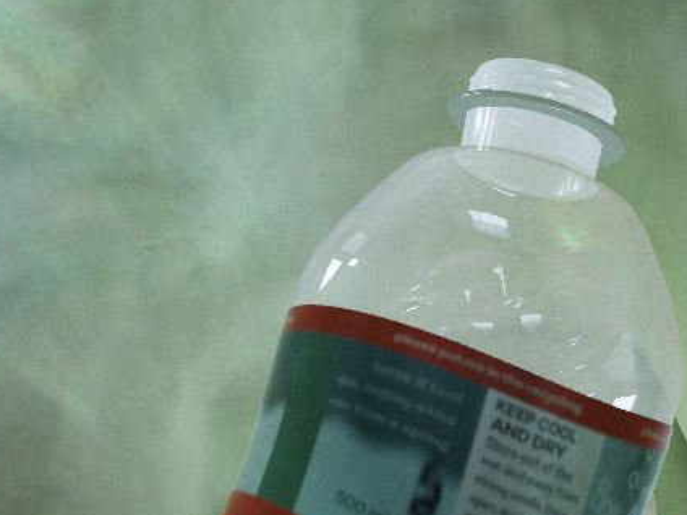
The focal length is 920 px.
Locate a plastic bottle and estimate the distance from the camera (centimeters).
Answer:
(426,488), 13.4 centimeters

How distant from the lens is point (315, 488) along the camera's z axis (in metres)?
0.139

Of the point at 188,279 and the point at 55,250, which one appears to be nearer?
the point at 55,250

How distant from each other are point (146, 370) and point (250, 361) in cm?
5.1

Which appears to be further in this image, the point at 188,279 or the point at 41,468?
the point at 188,279

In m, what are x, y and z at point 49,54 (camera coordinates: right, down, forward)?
(-0.044, -0.030, 0.136)

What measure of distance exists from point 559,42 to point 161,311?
98mm

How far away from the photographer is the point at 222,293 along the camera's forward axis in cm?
20.0

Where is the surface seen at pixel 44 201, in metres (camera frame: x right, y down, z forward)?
(-0.048, -0.009, 0.147)

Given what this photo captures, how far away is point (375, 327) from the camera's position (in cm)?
14.3

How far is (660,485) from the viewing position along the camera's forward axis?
0.252 m

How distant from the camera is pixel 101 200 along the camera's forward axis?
154 mm

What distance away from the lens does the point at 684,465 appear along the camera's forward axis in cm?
25.2

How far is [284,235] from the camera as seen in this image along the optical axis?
185 millimetres

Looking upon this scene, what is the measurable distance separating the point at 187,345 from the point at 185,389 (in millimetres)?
14

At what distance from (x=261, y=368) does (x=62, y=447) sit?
92 millimetres

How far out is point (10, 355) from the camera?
16.2cm
